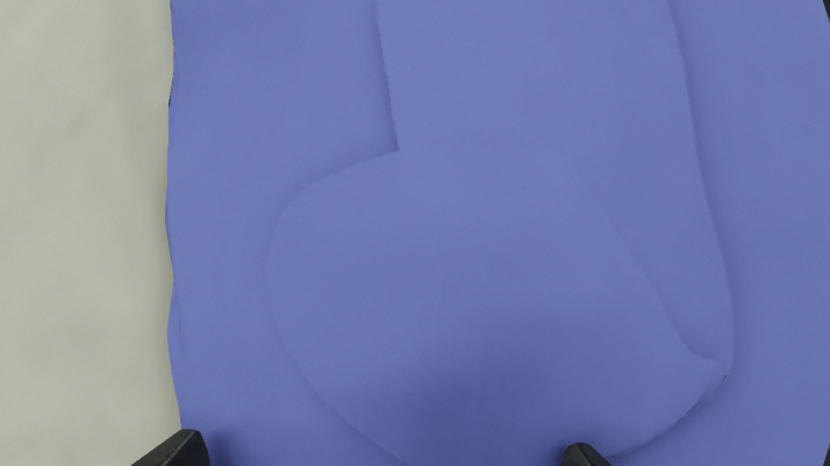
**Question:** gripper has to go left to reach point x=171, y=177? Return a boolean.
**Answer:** True

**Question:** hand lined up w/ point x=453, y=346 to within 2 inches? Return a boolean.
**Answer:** True

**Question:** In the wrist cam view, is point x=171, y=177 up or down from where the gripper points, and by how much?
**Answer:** Up by 2 inches.

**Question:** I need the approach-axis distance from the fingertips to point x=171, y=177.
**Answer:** 2 inches.

